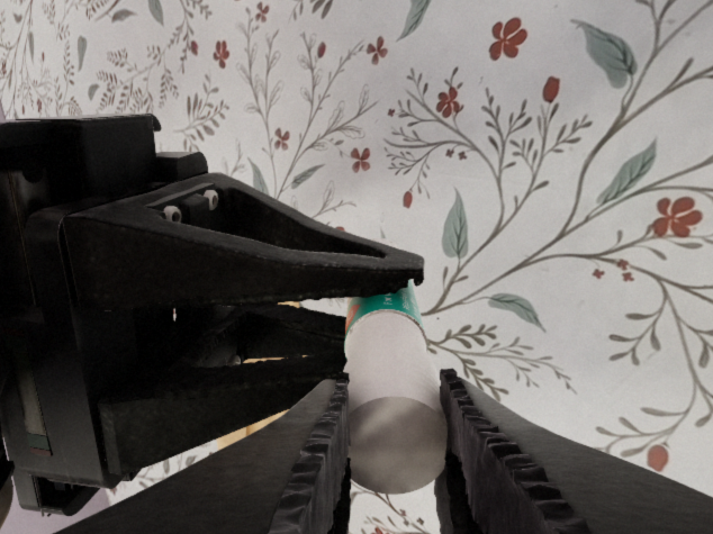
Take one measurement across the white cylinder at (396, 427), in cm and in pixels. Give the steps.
Physical span ≈ 2.7 cm
Opposite edges: (392, 338), (400, 493)
Span in pixels = √((400 - 392)² + (493 - 338)²) = 155 px
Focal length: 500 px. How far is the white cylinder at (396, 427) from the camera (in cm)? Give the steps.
Depth = focal length × physical span / span in pixels = 500 × 2.7 / 155 = 8.7 cm
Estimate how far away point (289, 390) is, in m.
0.125
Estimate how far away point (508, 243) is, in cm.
21.9
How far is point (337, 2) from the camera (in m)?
0.263
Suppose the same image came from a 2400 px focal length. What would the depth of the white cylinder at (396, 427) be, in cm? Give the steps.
Depth = focal length × physical span / span in pixels = 2400 × 2.7 / 155 = 41.8 cm
